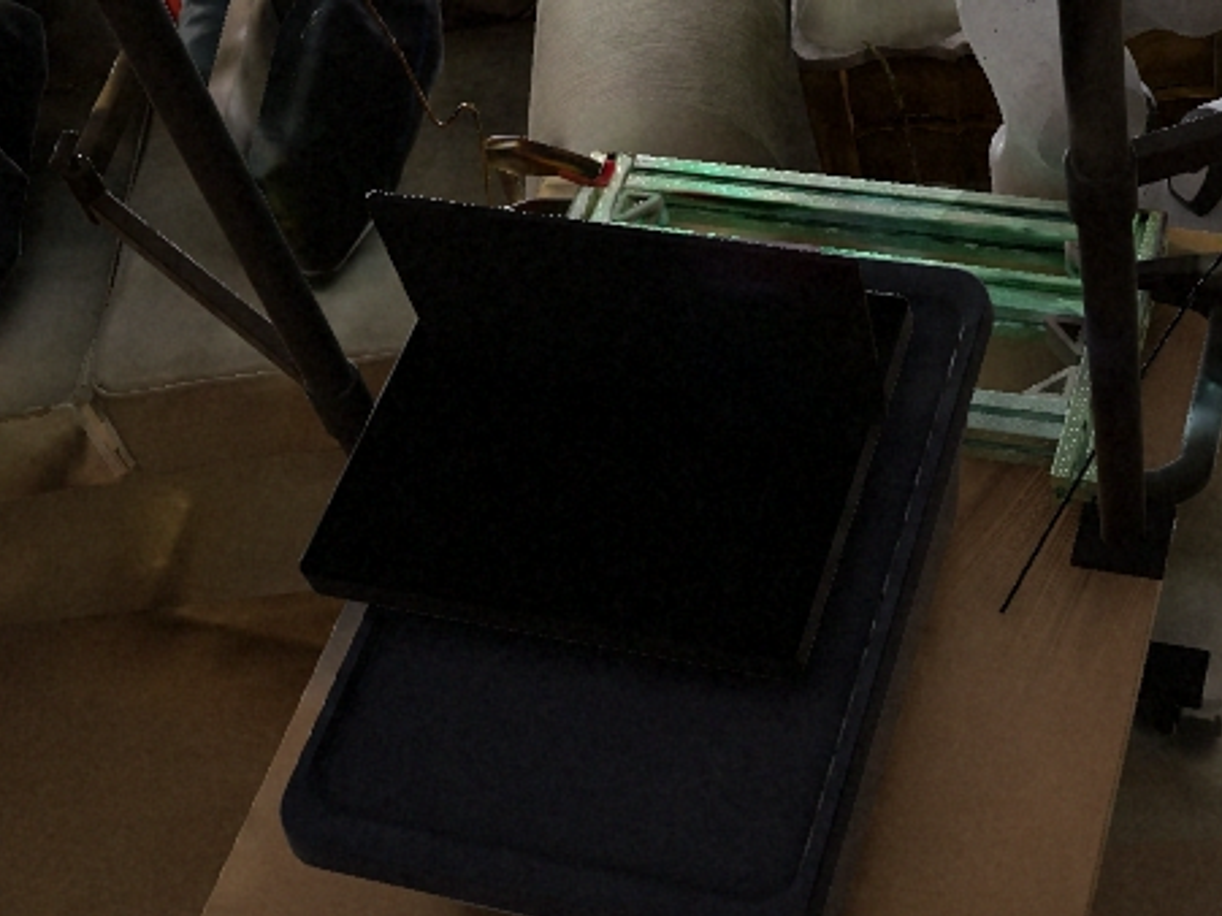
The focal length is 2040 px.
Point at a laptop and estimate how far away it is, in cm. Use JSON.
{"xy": [635, 359], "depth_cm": 136.5}
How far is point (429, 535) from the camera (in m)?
1.353
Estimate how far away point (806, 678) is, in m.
1.296
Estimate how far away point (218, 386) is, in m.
2.225
